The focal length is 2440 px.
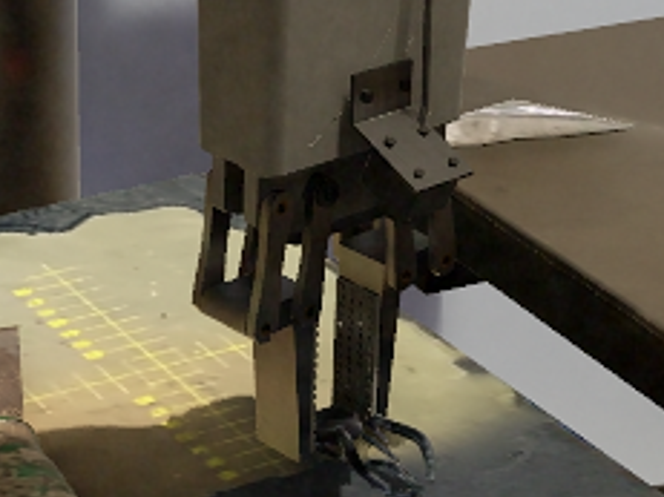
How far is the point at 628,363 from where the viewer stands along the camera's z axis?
0.964 meters

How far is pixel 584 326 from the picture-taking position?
98.6 centimetres

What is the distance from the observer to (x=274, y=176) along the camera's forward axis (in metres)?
0.808

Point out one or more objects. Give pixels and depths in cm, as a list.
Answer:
- clear plastic bag (481, 130): 109.3 cm

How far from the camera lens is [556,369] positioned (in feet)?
6.791

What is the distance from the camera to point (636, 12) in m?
1.958

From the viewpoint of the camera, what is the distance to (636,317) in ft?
3.121

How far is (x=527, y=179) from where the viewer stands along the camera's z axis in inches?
42.08

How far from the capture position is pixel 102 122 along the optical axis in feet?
5.718
